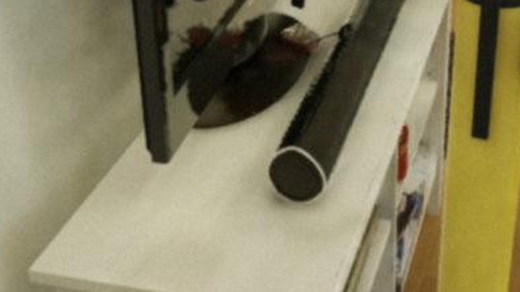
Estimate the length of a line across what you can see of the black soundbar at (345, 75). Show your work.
Actual size ≈ 7.6 cm
Endpoints: (322, 64), (368, 87)
Apparent size = √((368 − 322)² + (87 − 64)²) = 51 px
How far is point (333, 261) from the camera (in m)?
1.091
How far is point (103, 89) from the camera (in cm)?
141.4
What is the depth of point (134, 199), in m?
1.217
